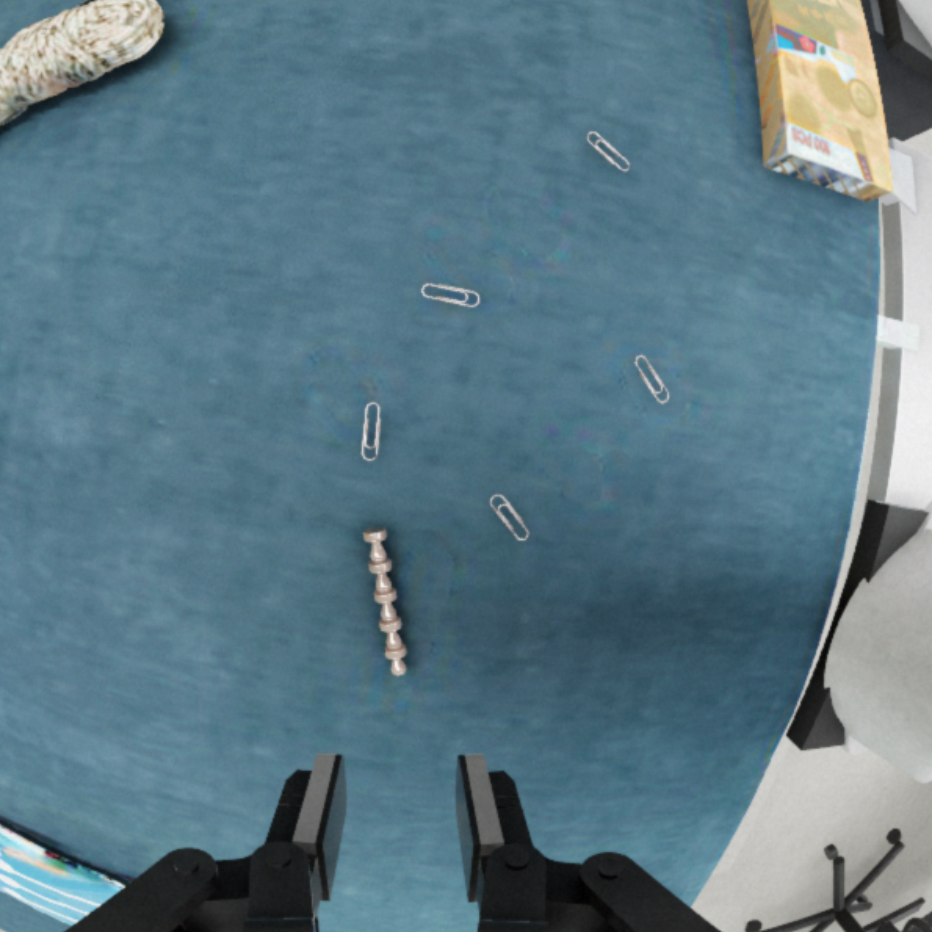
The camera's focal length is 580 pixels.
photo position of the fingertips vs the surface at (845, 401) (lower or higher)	lower
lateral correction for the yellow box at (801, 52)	right 9 inches
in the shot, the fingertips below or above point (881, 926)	above
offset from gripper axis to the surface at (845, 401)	right 10 inches, up 4 inches
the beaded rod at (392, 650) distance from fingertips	6 inches
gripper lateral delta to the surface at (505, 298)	right 2 inches
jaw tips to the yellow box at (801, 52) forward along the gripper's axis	5 inches
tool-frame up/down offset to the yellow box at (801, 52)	up 12 inches
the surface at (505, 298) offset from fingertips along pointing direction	6 inches
